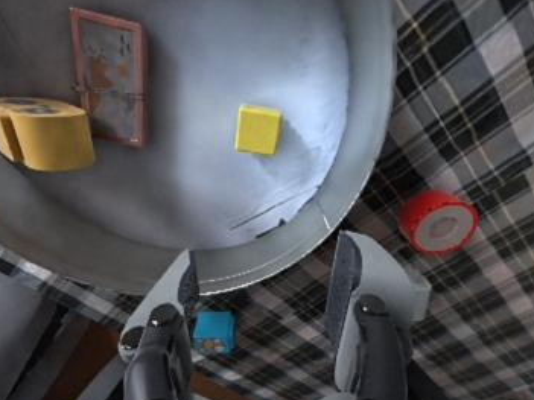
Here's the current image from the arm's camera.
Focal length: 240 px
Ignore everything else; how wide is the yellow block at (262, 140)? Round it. 0.03m
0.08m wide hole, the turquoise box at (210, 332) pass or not Yep
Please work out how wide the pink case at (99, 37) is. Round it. 0.04m
